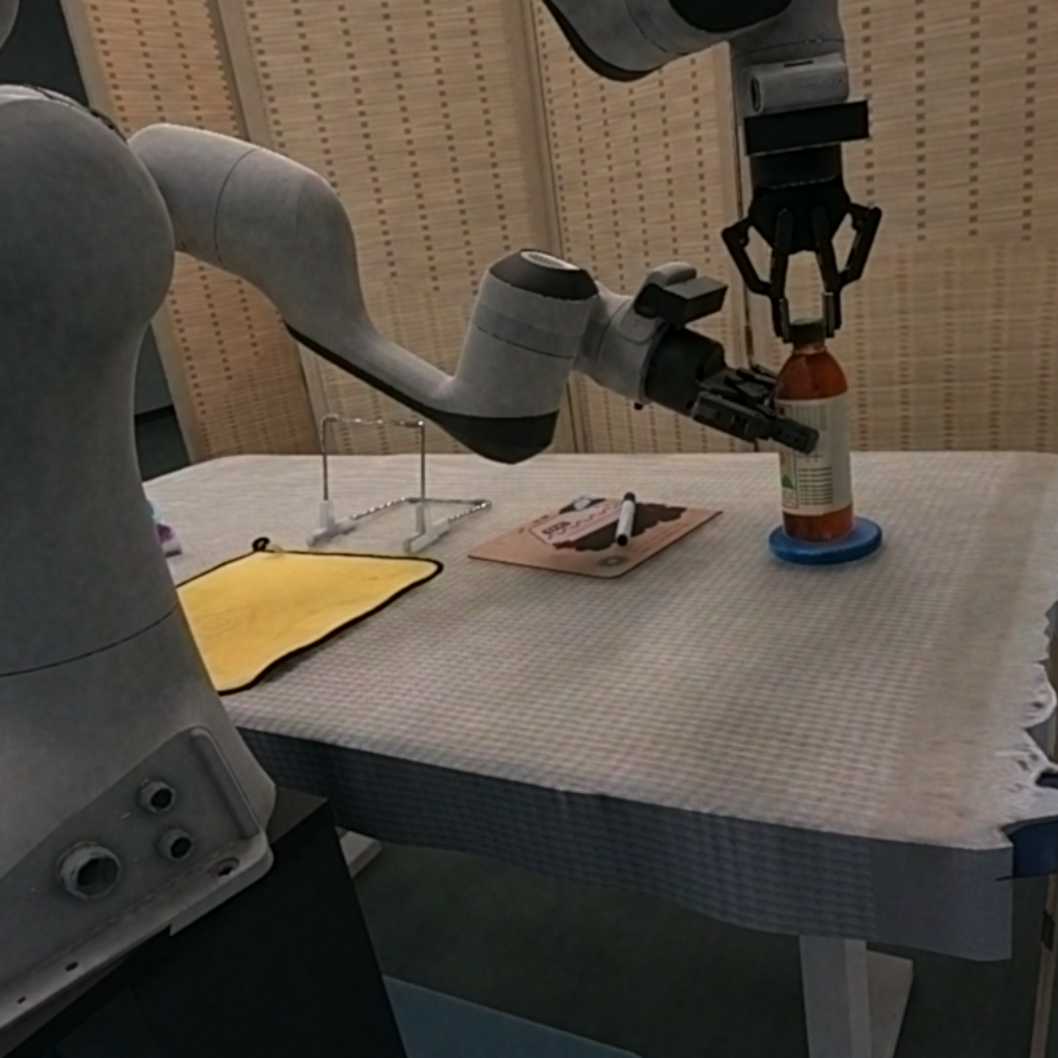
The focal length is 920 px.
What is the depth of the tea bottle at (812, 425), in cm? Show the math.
Real span ~ 17.4 cm
Edge pixels: (809, 343), (818, 542)
Span in pixels = sqrt((818 - 809)**2 + (542 - 343)**2) = 199 px
Depth = focal length * real span / span in pixels = 920 * 17.4 / 199 = 80.4 cm
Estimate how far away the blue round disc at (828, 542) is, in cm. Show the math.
Real span ~ 10.3 cm
Edge pixels: (768, 550), (881, 536)
Span in pixels = sqrt((881 - 768)**2 + (550 - 536)**2) = 114 px
Depth = focal length * real span / span in pixels = 920 * 10.3 / 114 = 83.1 cm
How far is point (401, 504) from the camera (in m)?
1.184
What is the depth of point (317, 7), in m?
1.466
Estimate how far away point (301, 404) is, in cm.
192.2
